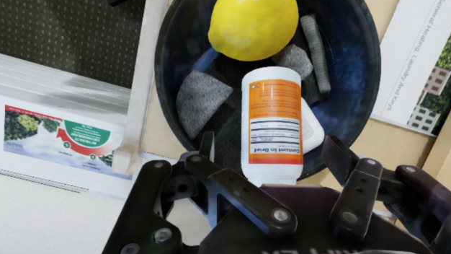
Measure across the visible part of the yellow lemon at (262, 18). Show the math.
True size: about 6.5 cm
Opposite edges: (215, 4), (296, 29)
Apparent size = sqrt((296 - 215)^2 + (29 - 4)^2) = 85 px
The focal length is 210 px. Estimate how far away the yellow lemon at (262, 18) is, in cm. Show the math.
Distance from the camera = focal length * true size / apparent size = 210 * 6.5 / 85 = 16.1 cm
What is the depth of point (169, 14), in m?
0.158
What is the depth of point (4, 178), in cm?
32.8
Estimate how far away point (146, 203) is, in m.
0.082
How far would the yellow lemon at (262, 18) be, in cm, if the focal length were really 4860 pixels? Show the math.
Distance from the camera = focal length * true size / apparent size = 4860 * 6.5 / 85 = 371.6 cm
